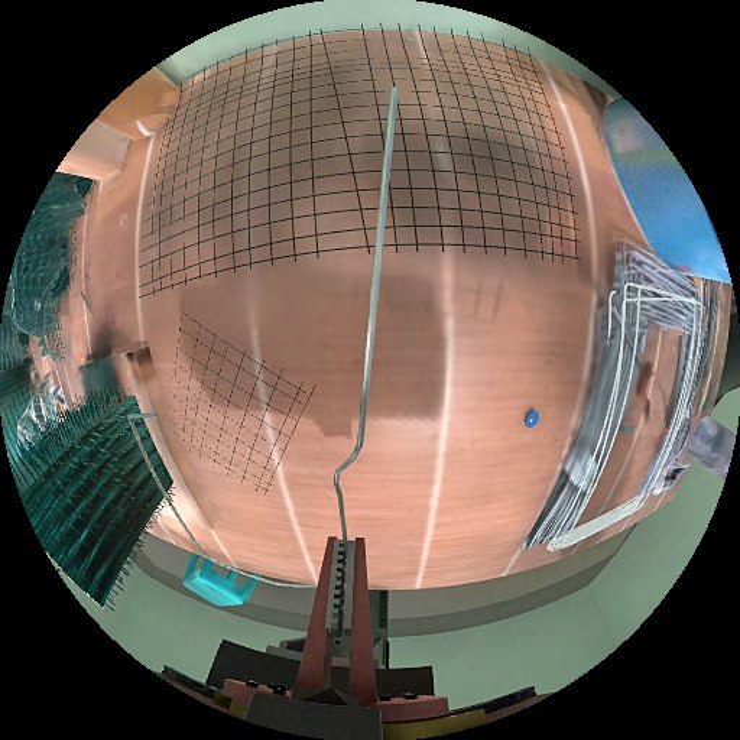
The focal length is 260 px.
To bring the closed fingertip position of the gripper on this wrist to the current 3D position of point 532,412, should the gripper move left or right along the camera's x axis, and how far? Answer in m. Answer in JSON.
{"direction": "right", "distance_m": 0.116}

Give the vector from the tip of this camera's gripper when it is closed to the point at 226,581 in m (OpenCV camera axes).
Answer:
(-0.763, 1.058, 0.794)

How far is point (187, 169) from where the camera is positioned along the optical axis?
10.6 centimetres

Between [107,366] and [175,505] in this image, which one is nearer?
[107,366]

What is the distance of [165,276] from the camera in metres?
0.130

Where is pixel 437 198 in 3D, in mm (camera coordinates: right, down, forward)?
(36, -91, 113)

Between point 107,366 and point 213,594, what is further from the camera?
point 213,594

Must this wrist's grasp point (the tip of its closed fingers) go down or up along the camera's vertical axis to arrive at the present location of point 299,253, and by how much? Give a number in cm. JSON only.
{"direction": "up", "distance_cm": 14.2}

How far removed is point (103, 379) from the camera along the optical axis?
0.143 m

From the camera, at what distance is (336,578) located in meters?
0.073

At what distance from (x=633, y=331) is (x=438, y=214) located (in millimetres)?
173

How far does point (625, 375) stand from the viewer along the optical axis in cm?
12.9

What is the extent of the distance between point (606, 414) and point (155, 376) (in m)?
0.356

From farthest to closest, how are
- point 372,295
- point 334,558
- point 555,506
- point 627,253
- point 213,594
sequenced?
point 213,594
point 555,506
point 627,253
point 334,558
point 372,295

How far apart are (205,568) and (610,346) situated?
1629 mm

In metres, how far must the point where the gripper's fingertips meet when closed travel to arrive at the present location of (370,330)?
0.096

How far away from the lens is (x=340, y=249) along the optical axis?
12.4 centimetres

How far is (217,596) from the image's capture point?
86.0cm

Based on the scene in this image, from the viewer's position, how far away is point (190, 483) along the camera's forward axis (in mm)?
172

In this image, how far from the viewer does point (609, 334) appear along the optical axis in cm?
12.3

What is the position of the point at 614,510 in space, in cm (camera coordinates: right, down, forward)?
(30.1, 17.3, 17.6)

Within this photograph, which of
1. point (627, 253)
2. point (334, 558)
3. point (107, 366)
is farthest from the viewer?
point (107, 366)

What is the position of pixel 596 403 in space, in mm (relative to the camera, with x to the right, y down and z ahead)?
(168, 25, 137)

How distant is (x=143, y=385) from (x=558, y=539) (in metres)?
0.425

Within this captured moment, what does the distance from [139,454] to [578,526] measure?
1.424 ft

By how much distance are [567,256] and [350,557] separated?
0.197m

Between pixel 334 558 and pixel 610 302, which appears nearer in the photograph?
pixel 334 558
